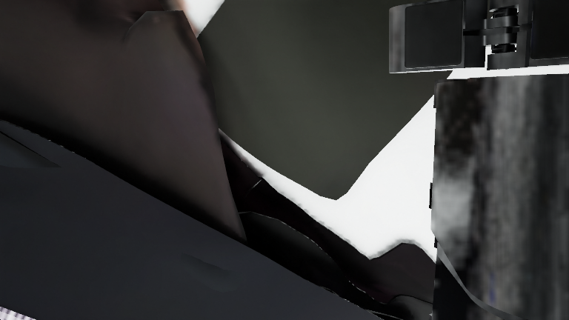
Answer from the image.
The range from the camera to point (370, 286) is 29 centimeters.
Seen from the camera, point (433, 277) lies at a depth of 30 centimeters.
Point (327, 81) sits 20 centimeters from the camera.
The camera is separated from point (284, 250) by 21 centimeters.
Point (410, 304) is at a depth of 31 centimeters.
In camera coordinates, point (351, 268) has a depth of 27 centimeters.
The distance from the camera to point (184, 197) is 16 centimeters.
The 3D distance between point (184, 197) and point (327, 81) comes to 9 centimeters.
